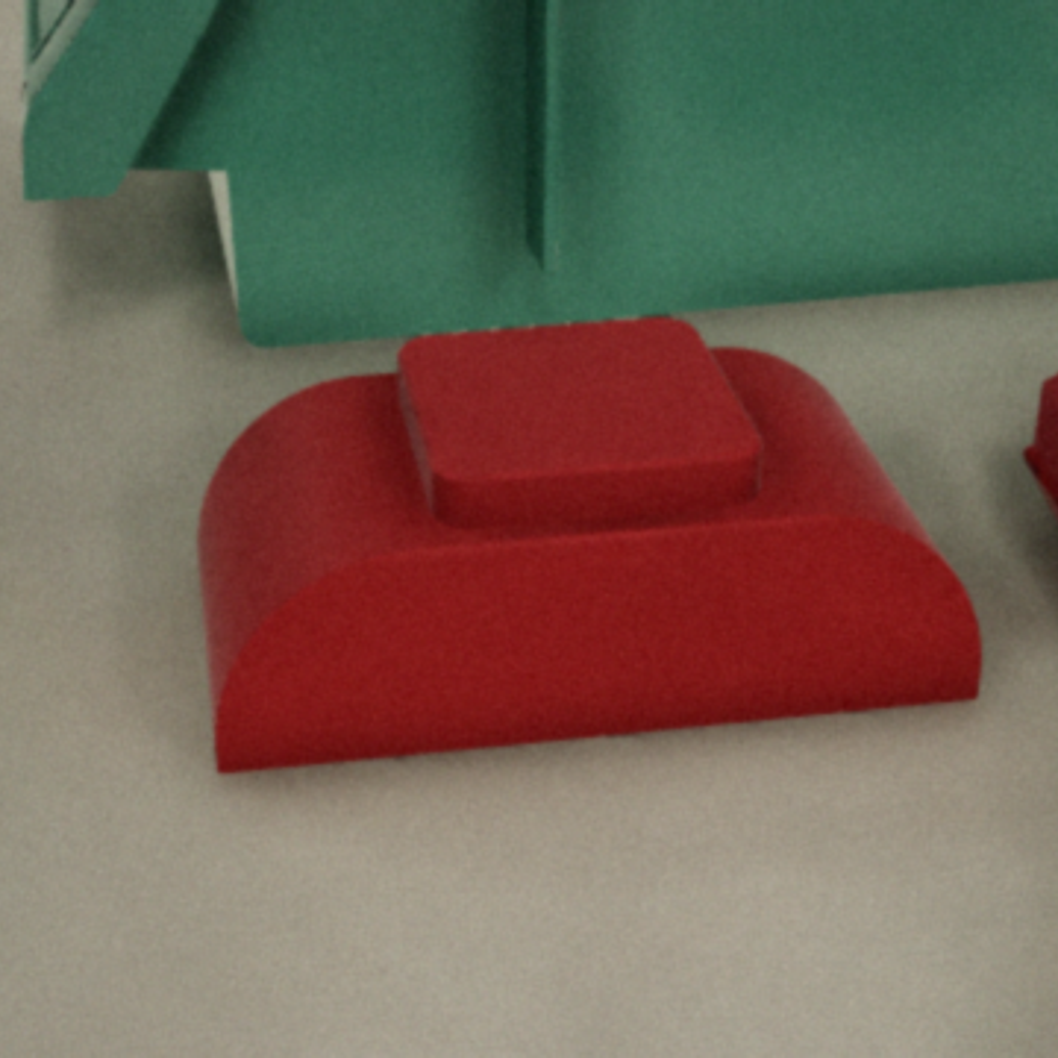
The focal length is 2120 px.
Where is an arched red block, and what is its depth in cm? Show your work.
Pixel: (695, 553)
Edge pixels: (199, 567), (904, 497)
Apparent span = sqrt((904 - 199)^2 + (567 - 497)^2) = 708 px
Actual span ≈ 5.8 cm
Depth = focal length * actual span / apparent span = 2120 * 5.8 / 708 = 17.4 cm
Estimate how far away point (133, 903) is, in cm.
15.7
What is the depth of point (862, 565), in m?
0.168
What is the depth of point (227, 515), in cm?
18.2
